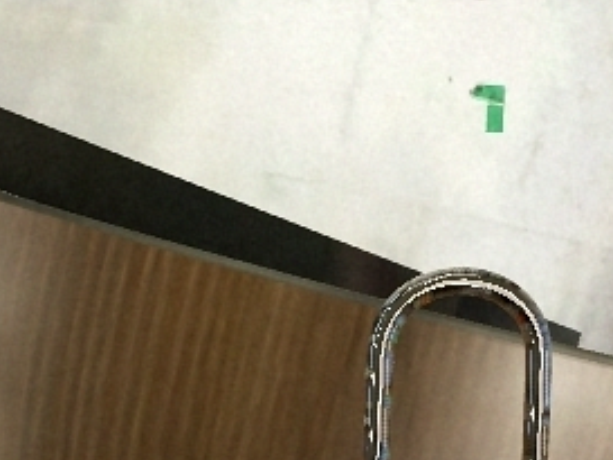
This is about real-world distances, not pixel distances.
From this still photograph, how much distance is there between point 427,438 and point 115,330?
2.44 inches

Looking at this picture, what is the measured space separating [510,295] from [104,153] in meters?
0.21

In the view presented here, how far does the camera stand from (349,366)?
0.10 meters

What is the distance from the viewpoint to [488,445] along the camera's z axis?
0.322 feet

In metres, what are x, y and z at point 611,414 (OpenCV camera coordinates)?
(0.056, 0.034, 0.095)

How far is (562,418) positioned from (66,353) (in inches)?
3.79

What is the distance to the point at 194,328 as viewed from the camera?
10.8cm

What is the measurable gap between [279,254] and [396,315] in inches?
10.25

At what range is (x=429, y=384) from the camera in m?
0.10

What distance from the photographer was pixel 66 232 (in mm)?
114

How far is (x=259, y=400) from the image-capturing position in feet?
0.34

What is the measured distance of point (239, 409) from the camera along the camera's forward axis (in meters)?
0.10

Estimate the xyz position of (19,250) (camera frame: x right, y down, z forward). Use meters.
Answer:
(-0.061, 0.004, 0.115)

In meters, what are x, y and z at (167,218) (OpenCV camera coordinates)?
(-0.064, -0.005, 0.268)

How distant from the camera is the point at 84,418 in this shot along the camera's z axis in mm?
109

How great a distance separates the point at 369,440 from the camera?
6.2 centimetres

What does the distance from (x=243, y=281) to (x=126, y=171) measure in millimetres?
160
